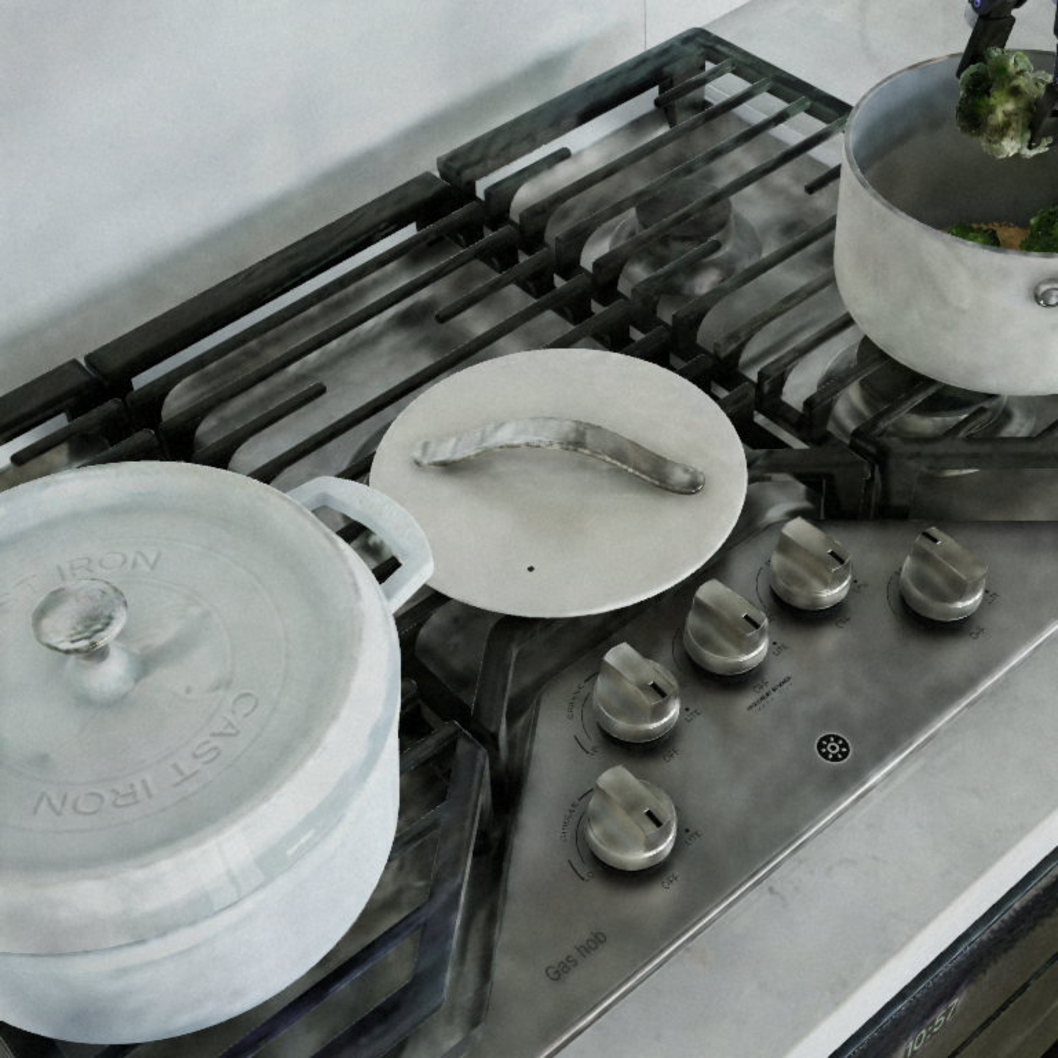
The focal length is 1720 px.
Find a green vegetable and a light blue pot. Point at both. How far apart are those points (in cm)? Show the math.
Green vegetable: pixel (1004, 76), depth ~ 87.6 cm
Light blue pot: pixel (98, 1002), depth ~ 66.6 cm
Offset in the image plane ~ 58.1 cm
Depth offset = 87.6 - 66.6 = 21.0 cm
Total distance = sqrt(offset in the image plane**2 + depth offset**2) = sqrt(58.1**2 + 21.0**2) = 61.8 cm
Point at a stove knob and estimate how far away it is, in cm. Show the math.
Location: (958, 588)
Edge pixels: (908, 556), (977, 605)
Size in pixels = sqrt((977 - 908)**2 + (605 - 556)**2) = 85 px
Real size ~ 4.3 cm
Distance from the camera = focal length * real size / size in pixels = 1720 * 4.3 / 85 = 87.0 cm
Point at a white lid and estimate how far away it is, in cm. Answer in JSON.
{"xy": [537, 522], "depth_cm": 89.5}
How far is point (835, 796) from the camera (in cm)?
82.9
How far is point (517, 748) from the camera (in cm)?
87.8
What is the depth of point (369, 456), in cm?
95.5
